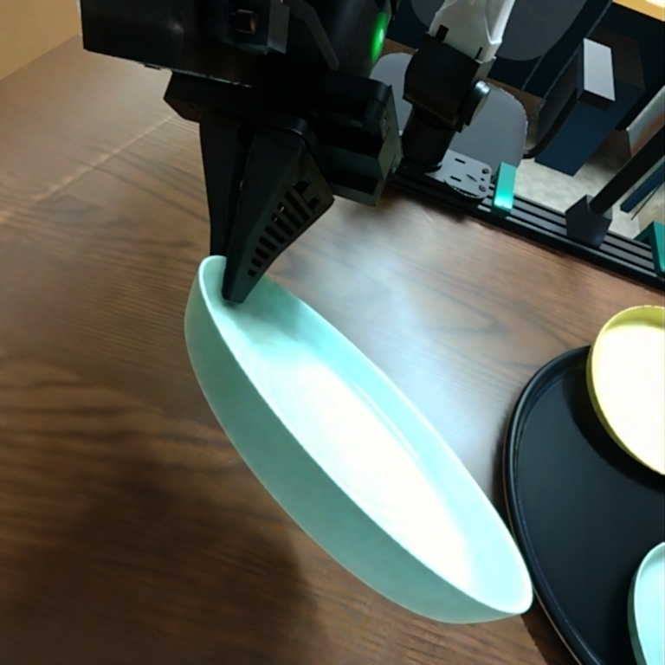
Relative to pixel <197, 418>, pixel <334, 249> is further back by 0.127m.
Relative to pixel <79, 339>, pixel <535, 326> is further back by 0.112m.
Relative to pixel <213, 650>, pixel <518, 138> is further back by 0.875m.
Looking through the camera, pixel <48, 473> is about 0.329m away.
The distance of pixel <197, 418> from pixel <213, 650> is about 0.170m.
